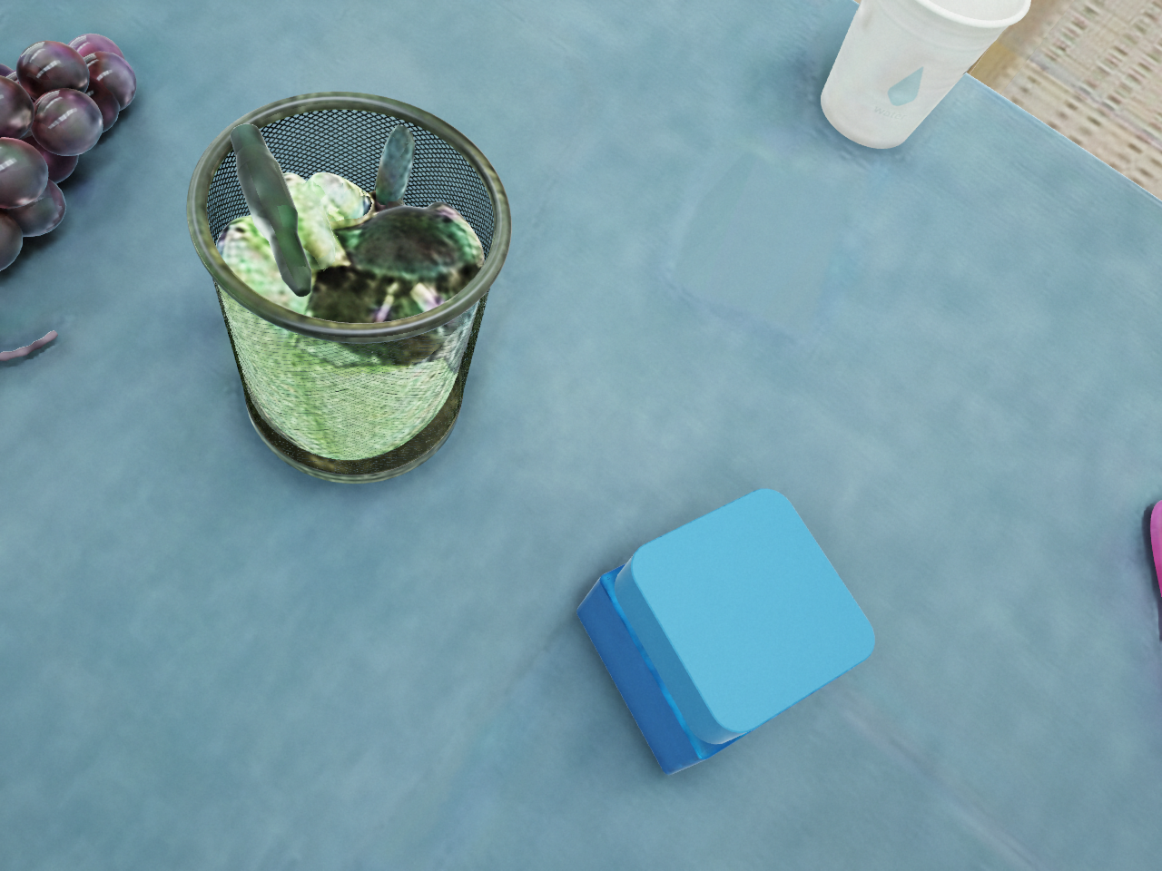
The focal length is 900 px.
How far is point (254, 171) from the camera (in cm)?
24.5
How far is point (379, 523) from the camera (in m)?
0.317
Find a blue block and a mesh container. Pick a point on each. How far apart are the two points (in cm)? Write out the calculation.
Blue block: at (715, 607), depth ≈ 26.6 cm
Mesh container: at (494, 186), depth ≈ 26.9 cm
Gap in the image plane ≈ 14.1 cm
Depth gap = 26.9 − 26.6 = 0.3 cm
Total distance = √(gap in the image plane² + depth gap²) = √(14.1² + 0.3²) = 14.1 cm
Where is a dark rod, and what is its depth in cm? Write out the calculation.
Position in the image: (281, 222)
Opposite edges: (252, 218), (293, 202)
Size in pixels = √((293 − 252)² + (218 − 202)²) = 44 px
Actual size ≈ 1.2 cm
Distance from the camera = focal length × actual size / size in pixels = 900 × 1.2 / 44 = 24.5 cm
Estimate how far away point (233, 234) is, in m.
0.270
